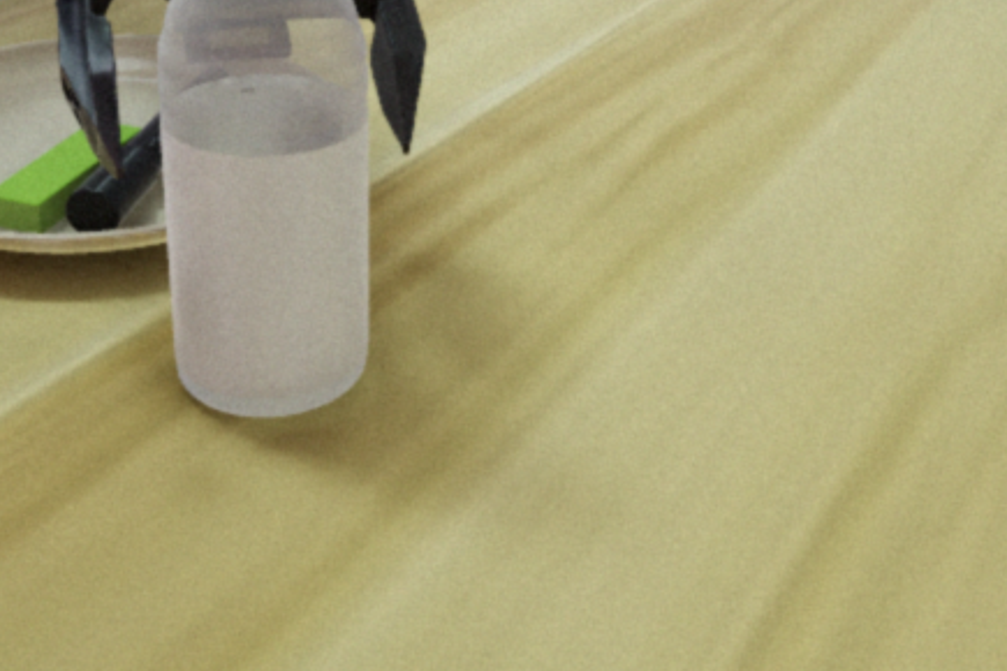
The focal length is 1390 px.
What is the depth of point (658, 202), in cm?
57.5
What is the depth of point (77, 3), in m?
0.434
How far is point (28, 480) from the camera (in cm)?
39.0
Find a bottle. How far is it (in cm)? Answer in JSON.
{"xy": [304, 163], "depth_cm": 39.0}
